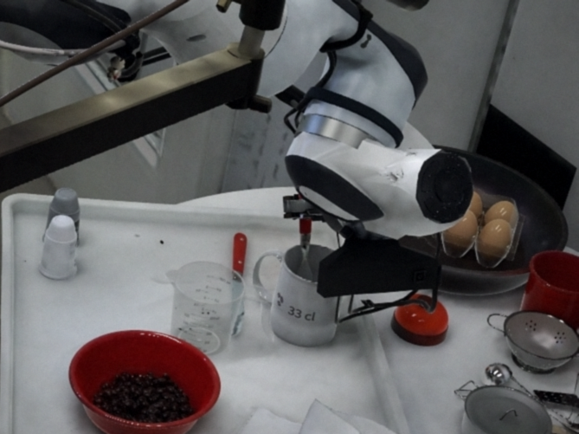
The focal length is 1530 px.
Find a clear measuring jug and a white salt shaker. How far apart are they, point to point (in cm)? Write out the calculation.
Clear measuring jug: pixel (209, 295), depth ≈ 179.6 cm
White salt shaker: pixel (57, 251), depth ≈ 182.0 cm
Difference in the image plane ≈ 18.9 cm
Depth difference = 182.0 - 179.6 = 2.4 cm
Distance = √(difference in the image plane² + depth difference²) = √(18.9² + 2.4²) = 19.1 cm
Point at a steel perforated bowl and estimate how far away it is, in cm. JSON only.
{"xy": [548, 327], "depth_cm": 189.2}
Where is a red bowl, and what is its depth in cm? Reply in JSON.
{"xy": [85, 382], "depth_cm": 165.8}
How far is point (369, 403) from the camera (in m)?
1.746
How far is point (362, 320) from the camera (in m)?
1.843
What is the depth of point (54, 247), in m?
1.817
